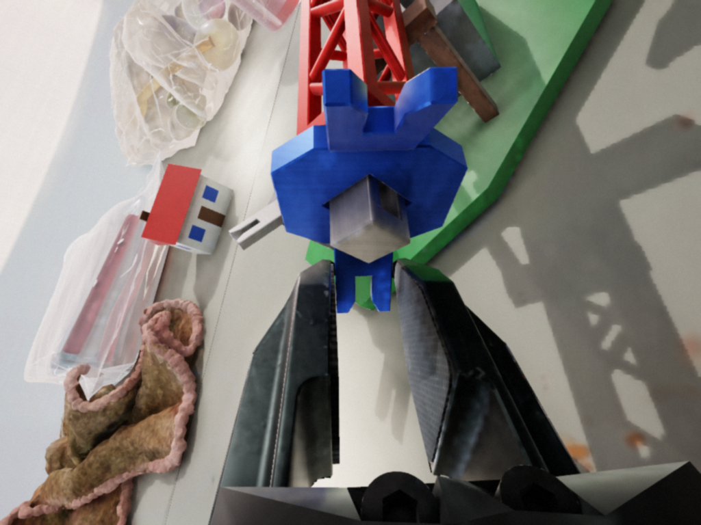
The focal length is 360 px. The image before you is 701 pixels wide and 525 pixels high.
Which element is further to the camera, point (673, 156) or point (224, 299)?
point (224, 299)

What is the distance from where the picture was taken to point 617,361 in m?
0.098

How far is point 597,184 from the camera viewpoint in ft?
0.380

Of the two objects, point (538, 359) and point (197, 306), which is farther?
point (197, 306)

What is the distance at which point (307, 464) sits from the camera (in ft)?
0.202

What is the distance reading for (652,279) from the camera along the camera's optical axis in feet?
0.323

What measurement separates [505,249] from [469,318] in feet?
0.249

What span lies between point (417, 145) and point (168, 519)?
29.6 cm

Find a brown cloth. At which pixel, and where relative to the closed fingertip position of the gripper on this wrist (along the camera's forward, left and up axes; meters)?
(80, 489), offset (0.181, 0.219, -0.179)

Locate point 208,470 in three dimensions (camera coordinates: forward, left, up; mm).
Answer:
(225, 89, -130)

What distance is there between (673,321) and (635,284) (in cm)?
1.3

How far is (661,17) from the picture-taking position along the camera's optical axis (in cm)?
11.7

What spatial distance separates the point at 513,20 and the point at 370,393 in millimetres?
167

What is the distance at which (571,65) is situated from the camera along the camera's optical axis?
0.429 ft

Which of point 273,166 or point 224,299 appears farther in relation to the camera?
point 224,299

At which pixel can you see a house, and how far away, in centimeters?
(183, 198), 31.0 centimeters

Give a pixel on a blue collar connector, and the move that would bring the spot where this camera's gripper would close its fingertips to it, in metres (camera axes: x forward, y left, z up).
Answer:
(407, 137), offset (-0.052, -0.005, 0.020)

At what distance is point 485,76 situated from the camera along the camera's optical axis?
0.148 metres

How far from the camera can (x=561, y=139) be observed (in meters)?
0.129

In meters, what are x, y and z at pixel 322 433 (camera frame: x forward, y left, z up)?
(0.061, 0.005, -0.029)
